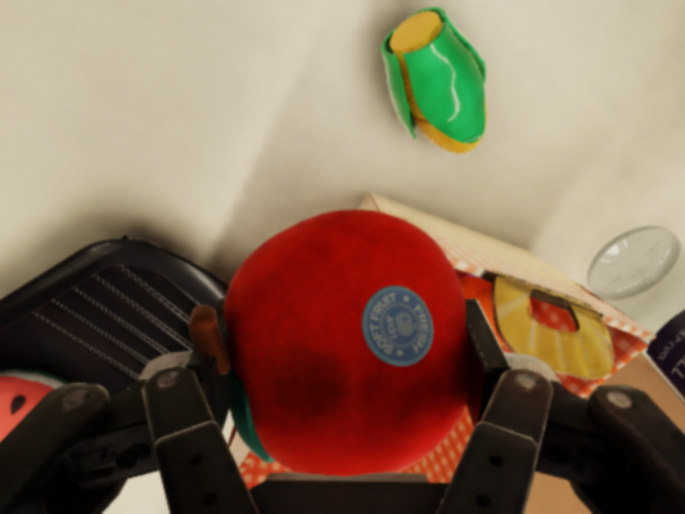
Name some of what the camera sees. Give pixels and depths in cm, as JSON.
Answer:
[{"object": "red toy fruit", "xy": [372, 315], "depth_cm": 11.1}]

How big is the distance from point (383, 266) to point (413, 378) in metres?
0.028

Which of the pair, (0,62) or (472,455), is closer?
(472,455)

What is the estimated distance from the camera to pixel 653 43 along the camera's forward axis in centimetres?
25.5

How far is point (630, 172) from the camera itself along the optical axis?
12.15 inches

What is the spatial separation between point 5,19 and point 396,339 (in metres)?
0.230

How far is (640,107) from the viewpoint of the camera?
27.9 centimetres

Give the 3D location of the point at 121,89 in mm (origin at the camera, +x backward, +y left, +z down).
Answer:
(-235, 111, -84)

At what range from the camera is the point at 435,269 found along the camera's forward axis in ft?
0.419

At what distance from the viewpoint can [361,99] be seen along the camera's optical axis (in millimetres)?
254

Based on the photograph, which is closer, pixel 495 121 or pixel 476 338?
pixel 476 338

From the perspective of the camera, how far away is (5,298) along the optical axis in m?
0.270

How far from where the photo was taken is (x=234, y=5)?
219mm

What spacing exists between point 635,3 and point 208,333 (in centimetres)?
27.4

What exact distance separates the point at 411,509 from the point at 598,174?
0.966 ft

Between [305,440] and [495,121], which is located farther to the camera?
[495,121]

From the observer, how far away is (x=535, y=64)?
10.02 inches

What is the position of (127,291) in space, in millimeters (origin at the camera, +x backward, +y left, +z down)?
(-311, 143, 23)
